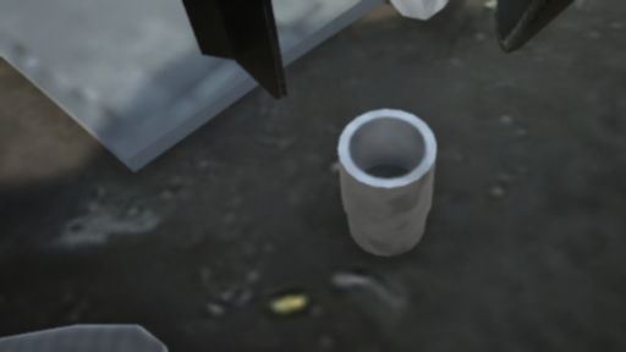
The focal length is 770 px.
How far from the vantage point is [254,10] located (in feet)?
0.37

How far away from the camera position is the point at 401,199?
20.8cm

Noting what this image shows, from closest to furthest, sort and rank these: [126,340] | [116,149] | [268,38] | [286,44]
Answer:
1. [268,38]
2. [126,340]
3. [116,149]
4. [286,44]

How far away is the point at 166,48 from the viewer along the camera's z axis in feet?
0.94

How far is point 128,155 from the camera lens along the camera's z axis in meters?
0.26

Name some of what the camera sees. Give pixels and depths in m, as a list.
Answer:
- short grey hollow cylinder [399,193]: 0.205 m

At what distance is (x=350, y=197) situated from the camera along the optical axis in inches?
8.49

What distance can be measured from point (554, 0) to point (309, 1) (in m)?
0.17

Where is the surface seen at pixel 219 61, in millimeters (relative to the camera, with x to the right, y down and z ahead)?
(-34, -42, 279)

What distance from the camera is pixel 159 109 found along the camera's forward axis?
268mm

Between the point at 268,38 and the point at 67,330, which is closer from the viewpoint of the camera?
the point at 268,38

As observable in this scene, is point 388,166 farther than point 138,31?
No

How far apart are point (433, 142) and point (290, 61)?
0.298 feet

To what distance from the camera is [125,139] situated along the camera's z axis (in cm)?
26.1

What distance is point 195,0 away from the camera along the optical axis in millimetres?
108

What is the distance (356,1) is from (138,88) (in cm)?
8.7

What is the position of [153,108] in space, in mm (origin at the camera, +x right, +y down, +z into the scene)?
(-56, -24, 269)

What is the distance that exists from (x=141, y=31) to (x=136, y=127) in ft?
0.16
